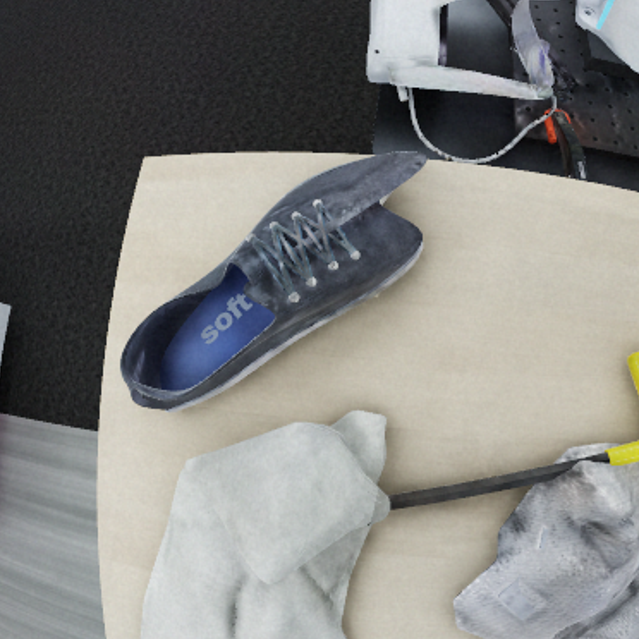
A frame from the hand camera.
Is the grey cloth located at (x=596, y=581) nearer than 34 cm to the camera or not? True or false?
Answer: true
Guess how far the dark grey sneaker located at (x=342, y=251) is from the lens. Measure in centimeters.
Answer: 26.3
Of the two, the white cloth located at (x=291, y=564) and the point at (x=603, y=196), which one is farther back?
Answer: point at (x=603, y=196)
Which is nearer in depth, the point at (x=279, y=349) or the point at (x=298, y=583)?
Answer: point at (x=298, y=583)
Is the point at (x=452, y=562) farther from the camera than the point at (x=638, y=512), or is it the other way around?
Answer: point at (x=452, y=562)
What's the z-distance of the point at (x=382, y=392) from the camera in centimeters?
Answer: 29.8
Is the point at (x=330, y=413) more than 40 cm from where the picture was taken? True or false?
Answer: false
